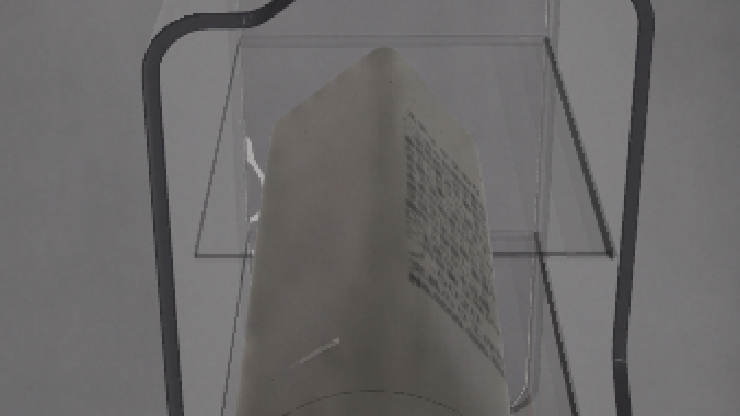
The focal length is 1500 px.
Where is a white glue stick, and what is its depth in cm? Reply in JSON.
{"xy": [366, 235], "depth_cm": 13.7}
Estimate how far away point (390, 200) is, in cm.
14.3
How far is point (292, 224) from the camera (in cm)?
15.1
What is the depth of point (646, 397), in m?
0.315
